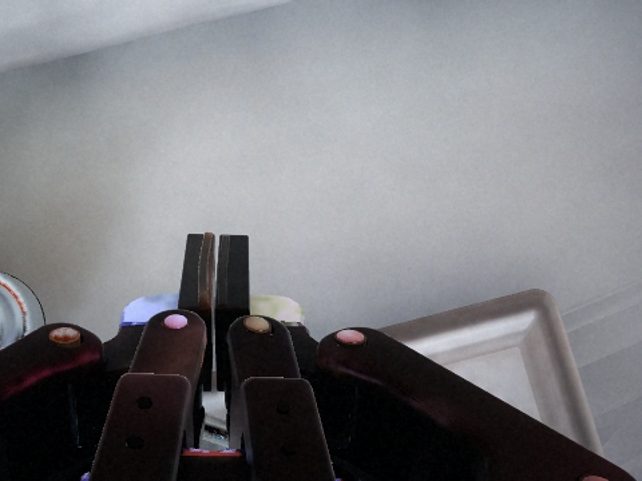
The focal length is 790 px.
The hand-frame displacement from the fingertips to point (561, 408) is 4.6 in to the right, 3.1 in down and 1.6 in forward.
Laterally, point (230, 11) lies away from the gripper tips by 0.2 in to the right.
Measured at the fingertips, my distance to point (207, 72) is 4.5 in.
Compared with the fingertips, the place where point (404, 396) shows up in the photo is lower.
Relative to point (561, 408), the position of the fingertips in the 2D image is higher.
